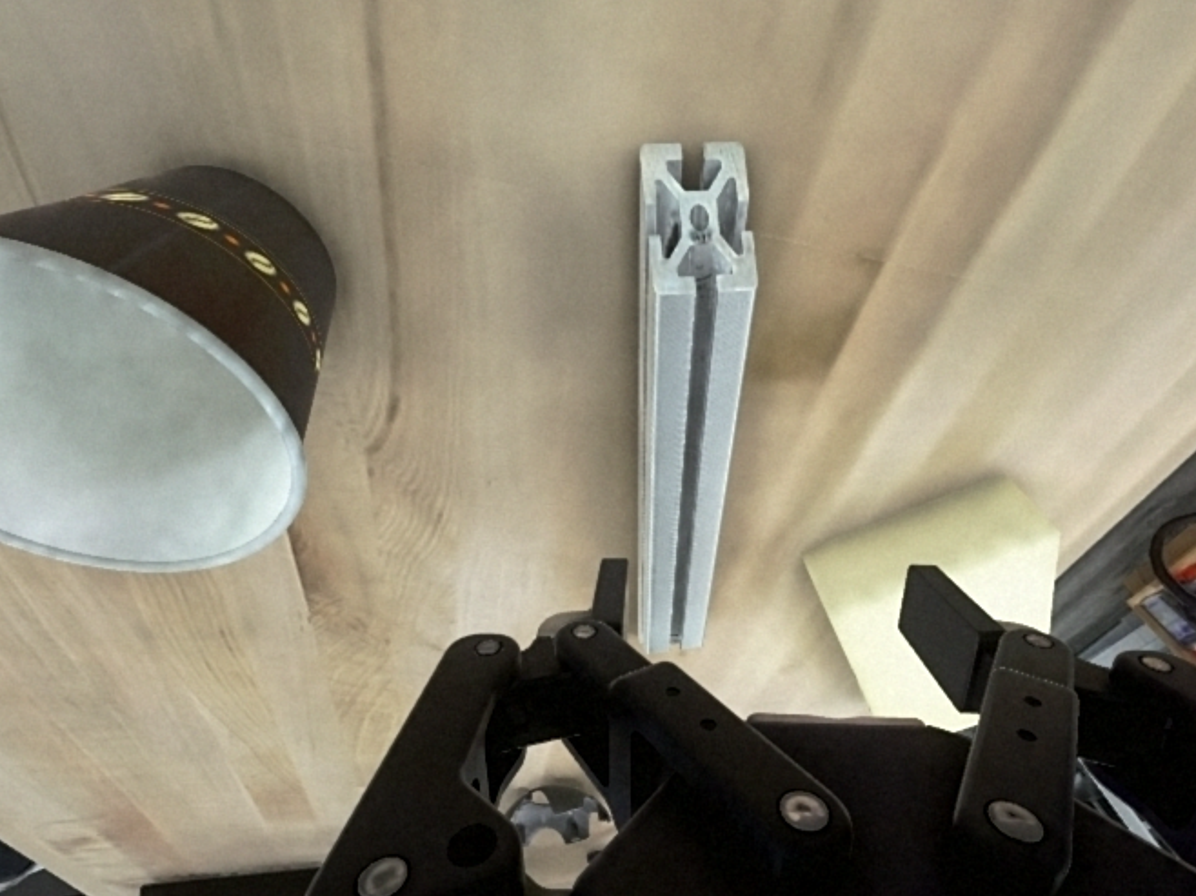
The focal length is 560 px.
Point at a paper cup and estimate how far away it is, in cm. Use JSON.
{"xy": [106, 326], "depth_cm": 17.8}
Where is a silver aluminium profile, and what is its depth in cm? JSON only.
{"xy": [675, 313], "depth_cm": 20.0}
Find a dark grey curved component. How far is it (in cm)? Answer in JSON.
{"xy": [571, 802], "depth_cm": 53.0}
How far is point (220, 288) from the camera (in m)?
0.13
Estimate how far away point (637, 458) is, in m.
0.29
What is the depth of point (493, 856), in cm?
6.7
